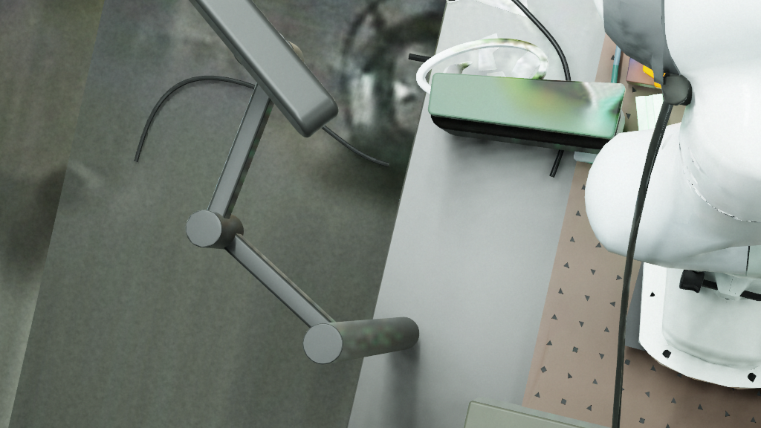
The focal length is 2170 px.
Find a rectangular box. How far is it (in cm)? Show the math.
Position in the image: (461, 101)
Edge pixels: (416, 78), (622, 105)
Size in pixels = √((622 − 416)² + (105 − 78)²) = 208 px
Physical size ≈ 19.3 cm
Distance = focal length × physical size ÷ size in pixels = 2170 × 19.3 ÷ 208 = 201.4 cm
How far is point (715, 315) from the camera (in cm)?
192.0
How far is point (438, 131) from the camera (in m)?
2.11
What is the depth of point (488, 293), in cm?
209.9
